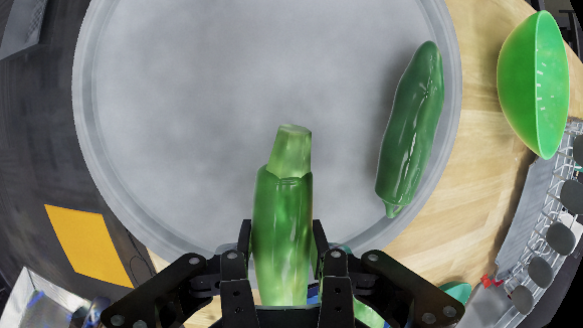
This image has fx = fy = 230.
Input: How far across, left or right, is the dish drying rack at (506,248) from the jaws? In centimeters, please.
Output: Right: 38.0 cm.
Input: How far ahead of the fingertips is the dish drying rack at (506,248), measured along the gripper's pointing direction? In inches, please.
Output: 1.5 in.
